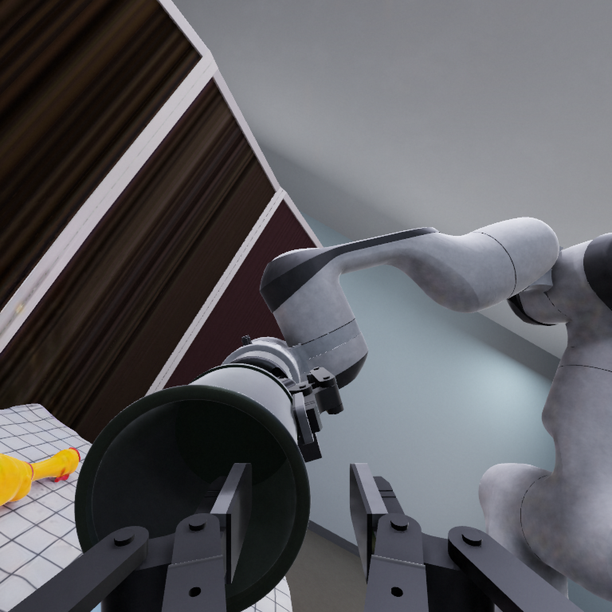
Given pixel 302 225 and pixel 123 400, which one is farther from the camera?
pixel 302 225

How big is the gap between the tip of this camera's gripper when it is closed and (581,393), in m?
0.485

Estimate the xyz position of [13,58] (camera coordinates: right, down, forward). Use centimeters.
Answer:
(-59.2, -50.0, 70.4)

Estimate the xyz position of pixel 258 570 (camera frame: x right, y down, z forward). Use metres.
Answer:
(-0.019, 0.106, 0.140)

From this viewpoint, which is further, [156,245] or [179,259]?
[179,259]

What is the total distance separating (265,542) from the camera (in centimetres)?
15.6

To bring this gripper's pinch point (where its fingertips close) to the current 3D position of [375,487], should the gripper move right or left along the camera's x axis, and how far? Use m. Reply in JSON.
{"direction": "right", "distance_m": 0.027}

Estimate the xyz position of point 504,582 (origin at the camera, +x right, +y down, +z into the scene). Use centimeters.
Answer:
(4.5, 6.4, 8.0)

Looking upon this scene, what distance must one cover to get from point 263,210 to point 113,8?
0.711 metres

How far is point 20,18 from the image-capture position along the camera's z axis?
702mm

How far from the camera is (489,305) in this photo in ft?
1.565

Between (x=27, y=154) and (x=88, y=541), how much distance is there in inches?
35.47

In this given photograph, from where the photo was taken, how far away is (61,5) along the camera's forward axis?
74.2 cm

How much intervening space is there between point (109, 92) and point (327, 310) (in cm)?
81.8

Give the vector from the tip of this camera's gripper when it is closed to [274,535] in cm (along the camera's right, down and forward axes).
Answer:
(-1.2, 2.7, 1.5)

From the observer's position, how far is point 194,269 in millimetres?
1183

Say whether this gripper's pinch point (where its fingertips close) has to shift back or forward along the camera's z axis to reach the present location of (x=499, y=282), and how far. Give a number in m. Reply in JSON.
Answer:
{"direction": "forward", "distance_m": 0.315}

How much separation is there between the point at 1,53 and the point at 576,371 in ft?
3.812

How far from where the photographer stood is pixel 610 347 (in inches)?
18.28

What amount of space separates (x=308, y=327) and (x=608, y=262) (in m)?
0.377

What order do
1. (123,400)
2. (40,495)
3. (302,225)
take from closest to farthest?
(40,495), (123,400), (302,225)

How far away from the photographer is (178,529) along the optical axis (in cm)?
9.9

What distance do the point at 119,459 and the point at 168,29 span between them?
1098 mm

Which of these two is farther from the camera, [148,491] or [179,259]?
[179,259]

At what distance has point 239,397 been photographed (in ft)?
0.437

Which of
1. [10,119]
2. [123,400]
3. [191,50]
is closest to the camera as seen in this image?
[10,119]

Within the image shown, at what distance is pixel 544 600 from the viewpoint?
75 mm
